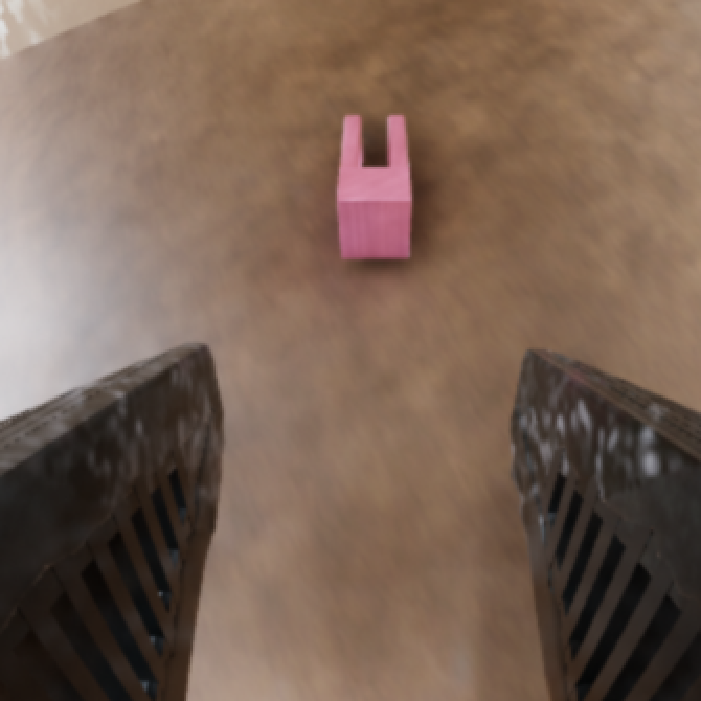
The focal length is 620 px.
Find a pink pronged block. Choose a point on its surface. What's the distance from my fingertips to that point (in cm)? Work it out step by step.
Where the fingertips would meet: pixel (368, 392), depth: about 7.4 cm
Pink pronged block: pixel (360, 214), depth: about 12.5 cm
Forward = object depth - fingertip depth = 12.5 - 7.4 = 5.1 cm
Right of the fingertips: about -0.2 cm
Down from the fingertips: about -3.1 cm
Distance = sqrt(forward^2 + right^2 + down^2) = sqrt(5.1^2 + (-0.2)^2 + (-3.1)^2) = 6.0 cm
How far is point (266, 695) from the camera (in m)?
0.094
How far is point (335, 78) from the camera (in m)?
0.170
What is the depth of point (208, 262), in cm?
13.9
